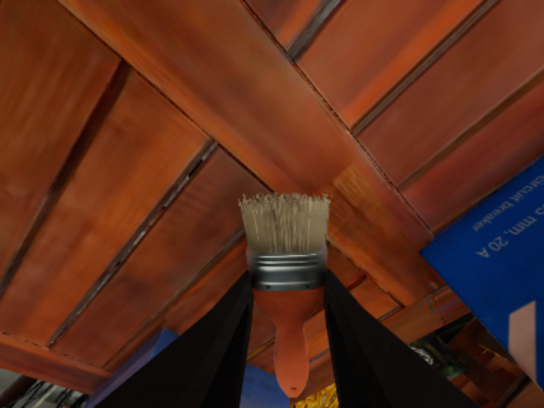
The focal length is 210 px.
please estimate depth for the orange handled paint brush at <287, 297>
The camera is 4.0 inches from the orange handled paint brush at <287, 297>.

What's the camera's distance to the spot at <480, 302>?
Depth: 3.5 inches.

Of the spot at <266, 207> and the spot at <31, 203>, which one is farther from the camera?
Looks like the spot at <31, 203>.

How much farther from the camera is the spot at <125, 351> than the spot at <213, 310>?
The spot at <125, 351> sits 4.5 inches further back.

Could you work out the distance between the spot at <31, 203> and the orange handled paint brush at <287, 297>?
Roughly 5.7 inches in a straight line.

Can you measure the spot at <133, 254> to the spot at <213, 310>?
I get 3.7 inches.

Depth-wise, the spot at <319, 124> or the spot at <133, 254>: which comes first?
Closer: the spot at <319, 124>

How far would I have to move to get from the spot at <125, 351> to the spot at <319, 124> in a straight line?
Straight line: 9.0 inches.

